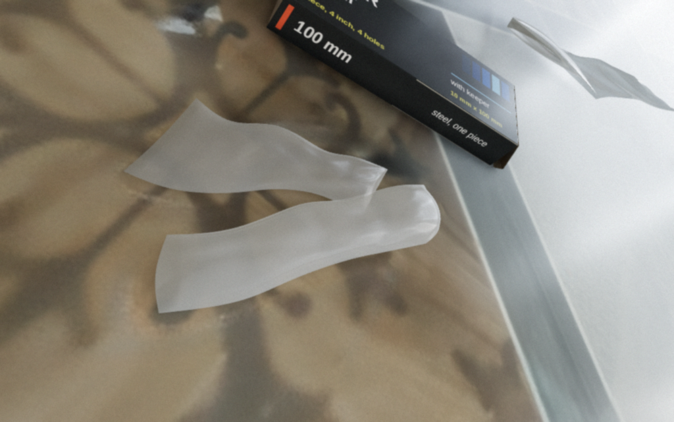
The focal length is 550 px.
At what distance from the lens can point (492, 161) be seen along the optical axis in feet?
0.93

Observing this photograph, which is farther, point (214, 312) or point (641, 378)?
point (641, 378)

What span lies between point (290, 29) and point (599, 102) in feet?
0.90

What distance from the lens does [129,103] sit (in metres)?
0.18

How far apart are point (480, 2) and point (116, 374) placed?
342mm

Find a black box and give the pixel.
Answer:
(402, 43)

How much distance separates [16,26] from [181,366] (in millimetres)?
121

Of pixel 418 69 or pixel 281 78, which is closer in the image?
pixel 281 78

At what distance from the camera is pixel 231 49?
223 millimetres

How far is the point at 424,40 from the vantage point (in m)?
0.27

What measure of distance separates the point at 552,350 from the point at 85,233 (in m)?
0.20

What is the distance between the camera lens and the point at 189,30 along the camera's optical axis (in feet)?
0.71

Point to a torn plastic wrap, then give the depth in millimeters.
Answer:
(304,241), 182 millimeters

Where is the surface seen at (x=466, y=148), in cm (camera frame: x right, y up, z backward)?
(6.6, 3.2, -27.9)

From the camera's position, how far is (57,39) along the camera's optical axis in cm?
18.1

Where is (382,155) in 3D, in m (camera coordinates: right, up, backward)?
(0.020, 0.025, -0.243)

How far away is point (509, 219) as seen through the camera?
0.27 metres

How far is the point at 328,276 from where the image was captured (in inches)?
7.64

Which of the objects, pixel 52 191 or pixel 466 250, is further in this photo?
pixel 466 250
